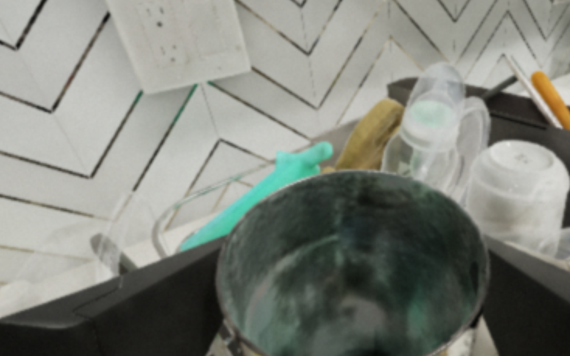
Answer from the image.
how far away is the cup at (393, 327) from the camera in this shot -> 14.9 cm
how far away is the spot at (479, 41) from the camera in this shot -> 60.0 cm
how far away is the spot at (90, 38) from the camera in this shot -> 42.6 cm
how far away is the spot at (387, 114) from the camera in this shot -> 29.8 cm
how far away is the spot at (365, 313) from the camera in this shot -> 15.3 cm
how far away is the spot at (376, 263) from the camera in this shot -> 13.7 cm
